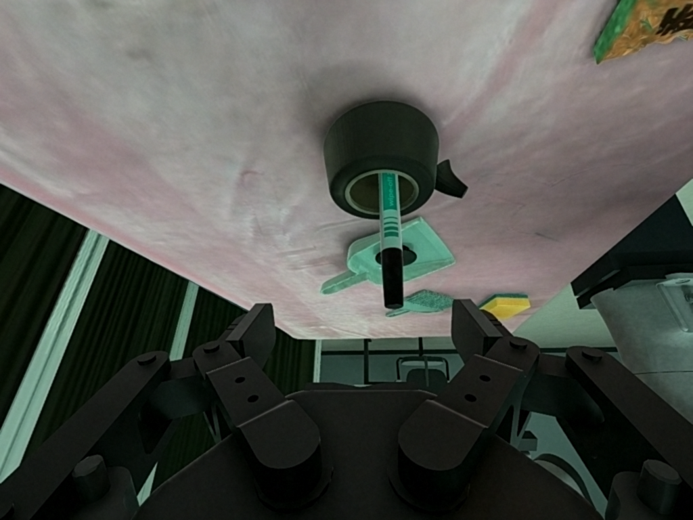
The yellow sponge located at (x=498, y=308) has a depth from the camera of six hundred thirty-six millimetres.
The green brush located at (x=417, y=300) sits six hundred fifty-six millimetres from the camera.
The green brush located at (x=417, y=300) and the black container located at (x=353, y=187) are four hundred twelve millimetres apart.
